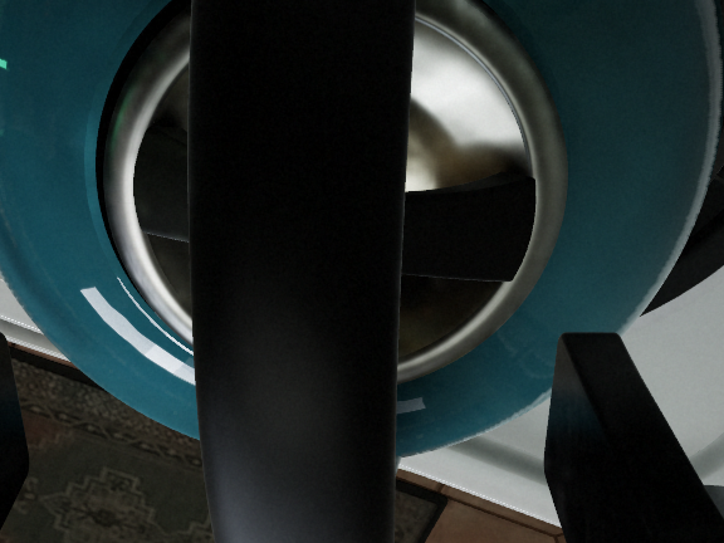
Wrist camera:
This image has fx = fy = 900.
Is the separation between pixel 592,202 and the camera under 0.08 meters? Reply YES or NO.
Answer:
NO
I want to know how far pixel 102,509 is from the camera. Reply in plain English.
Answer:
The camera is 1.47 meters from pixel 102,509.
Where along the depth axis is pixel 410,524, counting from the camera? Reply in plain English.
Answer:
About 1.50 meters from the camera.
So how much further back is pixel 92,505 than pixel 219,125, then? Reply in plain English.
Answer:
That's about 1.36 meters.
